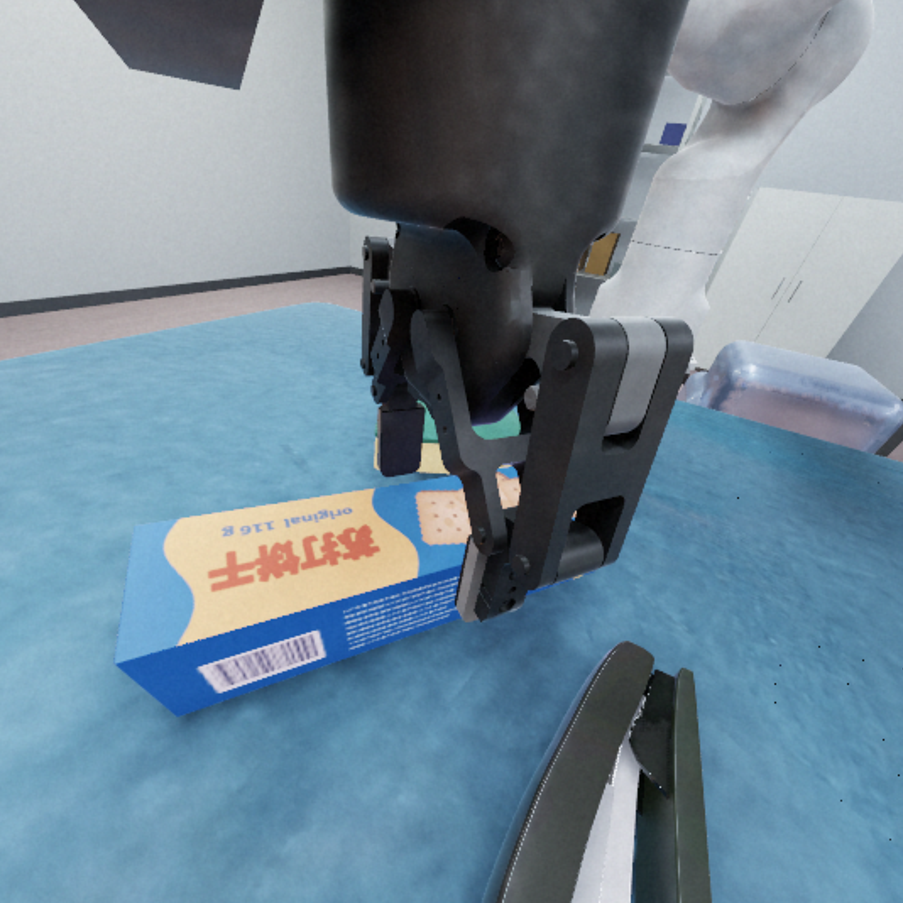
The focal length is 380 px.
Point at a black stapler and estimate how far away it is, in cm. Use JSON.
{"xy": [636, 751], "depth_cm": 13.2}
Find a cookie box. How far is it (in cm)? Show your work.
Pixel: (291, 560)
Endpoints: (278, 504), (304, 672)
Apparent span = √((304 - 278)² + (672 - 504)²) = 170 px
Physical span ≈ 7.2 cm
Distance from the camera = focal length · physical span / apparent span = 380 · 7.2 / 170 = 16.1 cm
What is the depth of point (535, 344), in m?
0.085
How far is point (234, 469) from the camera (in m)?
0.266
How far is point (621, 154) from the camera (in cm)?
7.7
